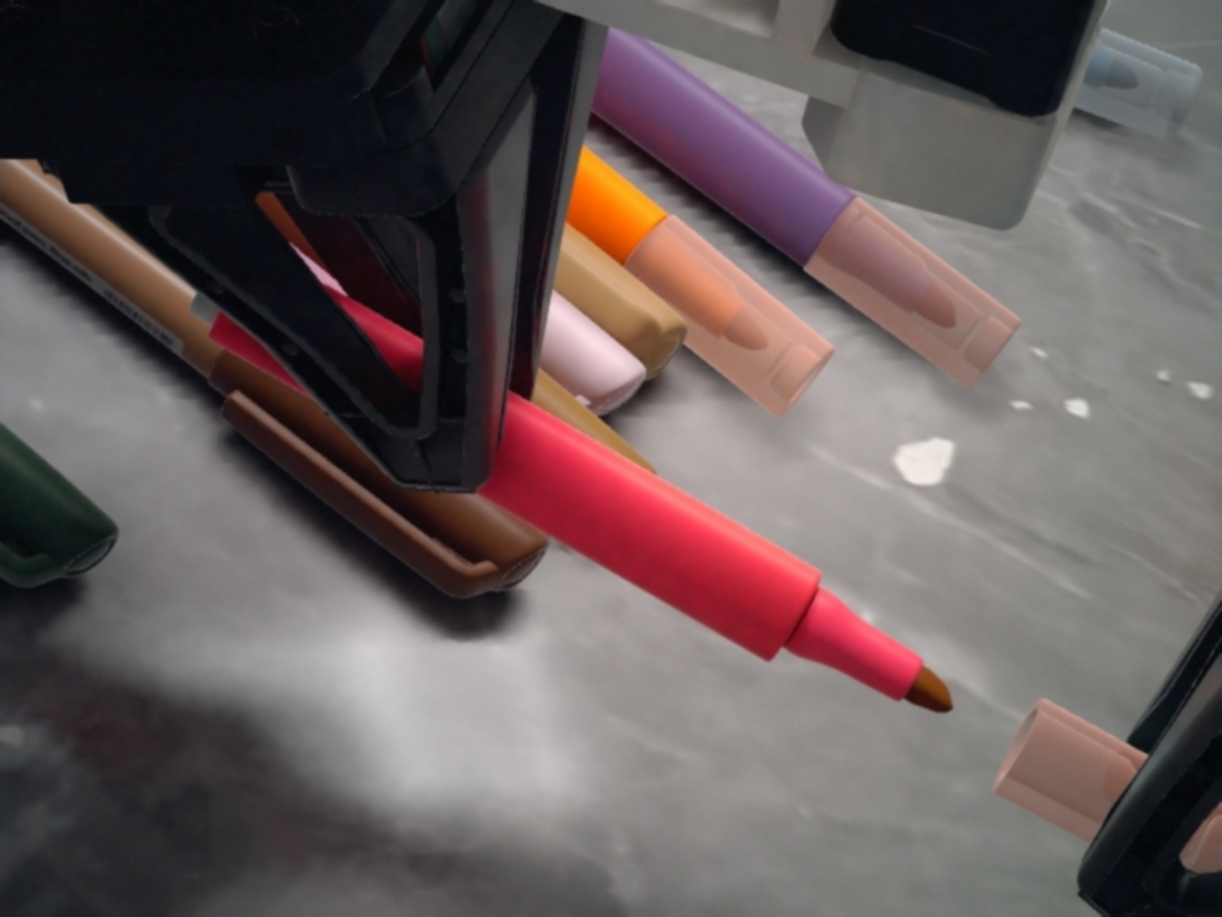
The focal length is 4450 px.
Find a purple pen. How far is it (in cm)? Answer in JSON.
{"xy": [707, 123], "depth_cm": 75.3}
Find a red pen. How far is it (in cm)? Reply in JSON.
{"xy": [745, 588], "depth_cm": 63.6}
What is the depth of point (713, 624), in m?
0.640
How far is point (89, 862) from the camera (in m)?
0.635
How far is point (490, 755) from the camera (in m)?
0.673
